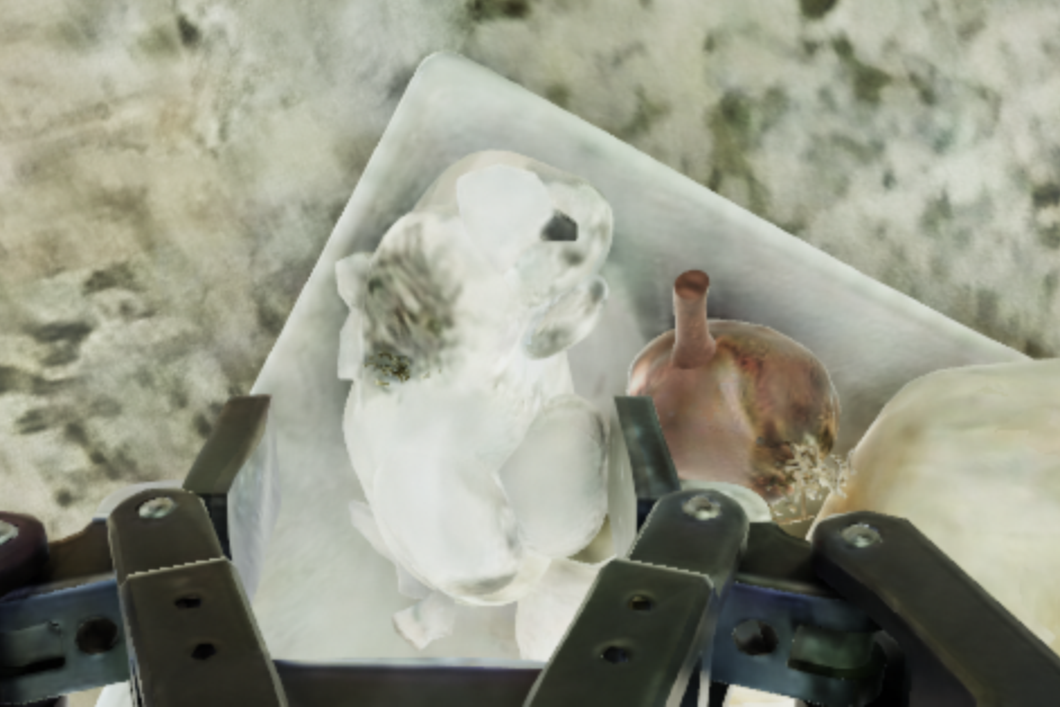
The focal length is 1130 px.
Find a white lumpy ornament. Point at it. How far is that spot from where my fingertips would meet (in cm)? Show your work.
Where the fingertips would meet: pixel (442, 440), depth: about 19.3 cm
White lumpy ornament: pixel (426, 397), depth: about 17.6 cm
Ahead = object depth - fingertip depth = 17.6 - 19.3 = -1.7 cm
Right of the fingertips: about -0.2 cm
Down from the fingertips: about -0.9 cm
Total distance = sqrt(ahead^2 + right^2 + down^2) = sqrt((-1.7)^2 + (-0.2)^2 + (-0.9)^2) = 1.9 cm
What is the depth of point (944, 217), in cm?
24.2
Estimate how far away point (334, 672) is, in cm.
11.6
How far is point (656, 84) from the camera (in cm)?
21.9
